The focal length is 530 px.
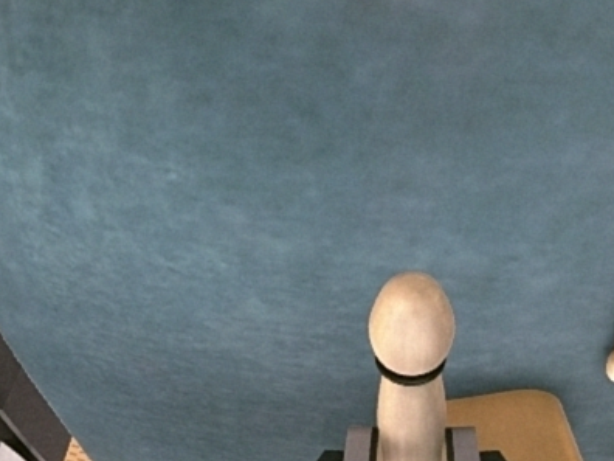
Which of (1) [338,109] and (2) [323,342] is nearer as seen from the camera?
(1) [338,109]

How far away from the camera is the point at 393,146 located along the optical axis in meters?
0.165

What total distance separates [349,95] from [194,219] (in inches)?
3.12

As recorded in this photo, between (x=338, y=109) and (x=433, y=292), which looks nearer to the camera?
(x=433, y=292)

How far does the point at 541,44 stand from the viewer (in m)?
0.133

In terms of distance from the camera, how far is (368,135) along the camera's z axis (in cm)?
16.3

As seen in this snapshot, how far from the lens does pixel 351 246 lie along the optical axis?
0.643ft

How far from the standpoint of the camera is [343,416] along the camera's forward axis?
0.285 m

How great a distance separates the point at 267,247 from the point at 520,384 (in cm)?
14.9

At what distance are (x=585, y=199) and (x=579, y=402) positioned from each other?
0.151 metres

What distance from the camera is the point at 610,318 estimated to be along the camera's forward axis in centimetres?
20.7

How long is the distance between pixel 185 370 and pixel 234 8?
0.194m

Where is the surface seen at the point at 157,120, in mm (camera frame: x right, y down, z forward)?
(-51, -36, 171)

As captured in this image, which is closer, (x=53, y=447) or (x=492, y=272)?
(x=492, y=272)

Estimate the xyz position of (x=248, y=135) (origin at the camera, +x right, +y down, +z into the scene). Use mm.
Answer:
(-19, -30, 170)

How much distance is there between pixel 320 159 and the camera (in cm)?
17.2

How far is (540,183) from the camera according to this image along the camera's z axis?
0.166 m
